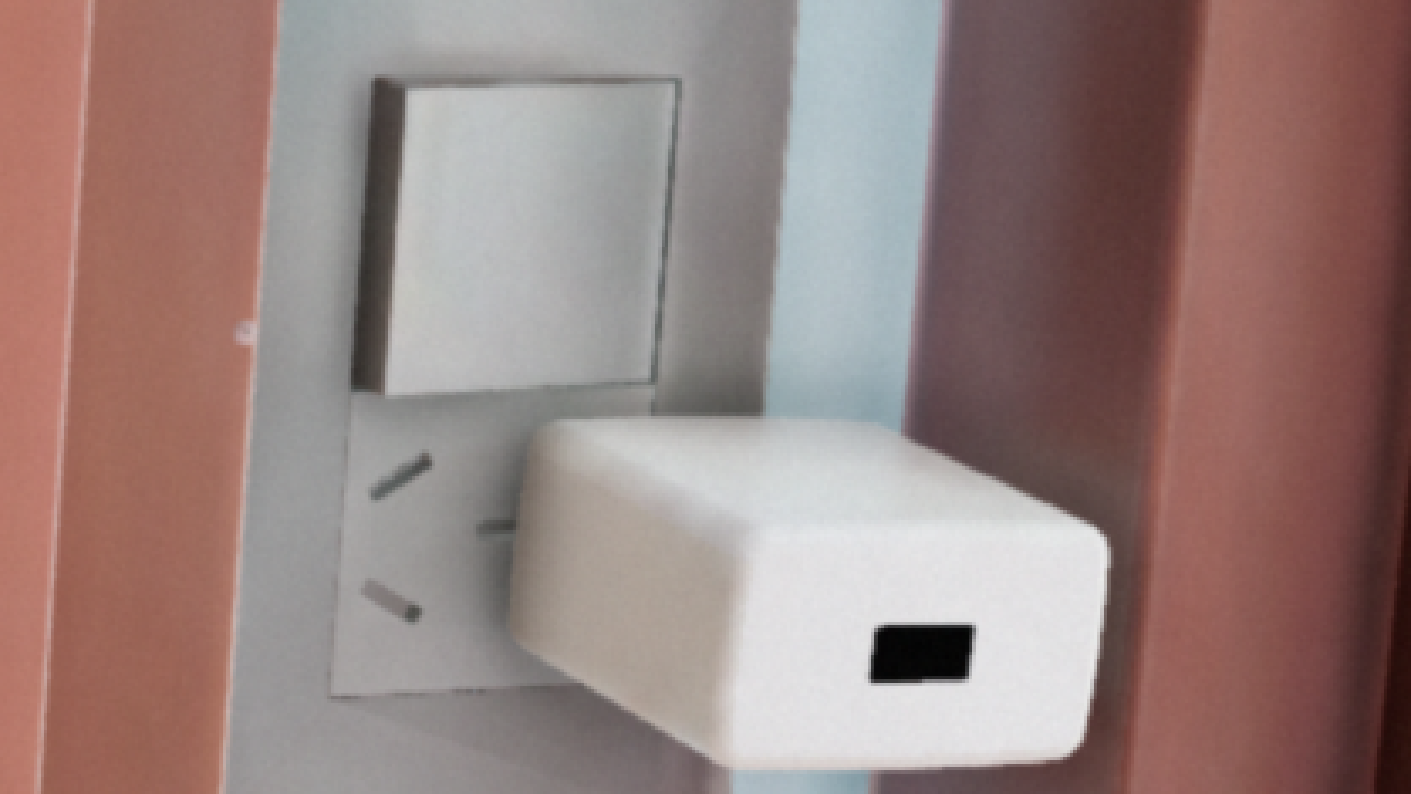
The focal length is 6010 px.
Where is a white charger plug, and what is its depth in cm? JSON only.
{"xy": [676, 538], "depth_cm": 66.8}
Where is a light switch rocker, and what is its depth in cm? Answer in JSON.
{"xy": [450, 299], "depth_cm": 68.7}
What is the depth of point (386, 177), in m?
0.681
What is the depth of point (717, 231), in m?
0.706
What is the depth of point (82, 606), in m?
0.617
